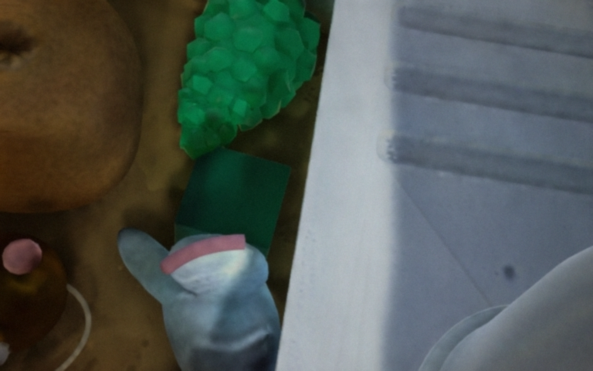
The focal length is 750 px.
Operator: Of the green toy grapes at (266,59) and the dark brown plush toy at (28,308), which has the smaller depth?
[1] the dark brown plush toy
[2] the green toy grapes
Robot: [1]
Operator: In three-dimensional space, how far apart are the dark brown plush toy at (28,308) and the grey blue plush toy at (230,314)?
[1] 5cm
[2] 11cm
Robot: [1]
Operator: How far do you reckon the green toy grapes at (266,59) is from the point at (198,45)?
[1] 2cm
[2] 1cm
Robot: [1]
